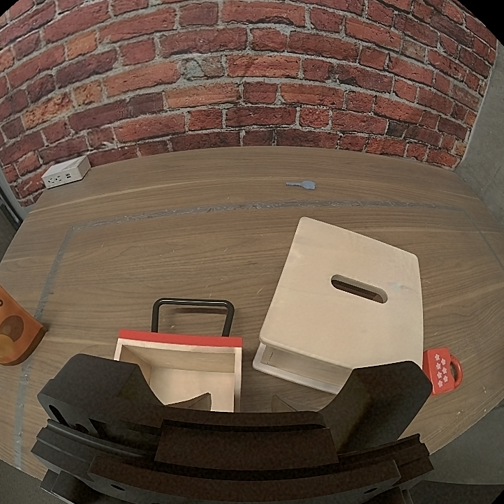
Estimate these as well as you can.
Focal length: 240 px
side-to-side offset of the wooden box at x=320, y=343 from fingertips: 6.0 centimeters to the right
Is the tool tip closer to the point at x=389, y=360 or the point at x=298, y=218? the point at x=389, y=360
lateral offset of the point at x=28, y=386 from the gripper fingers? 31.2 centimeters to the left
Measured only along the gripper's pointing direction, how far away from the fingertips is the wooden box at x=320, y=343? about 3.7 centimeters
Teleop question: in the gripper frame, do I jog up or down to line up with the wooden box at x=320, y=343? up
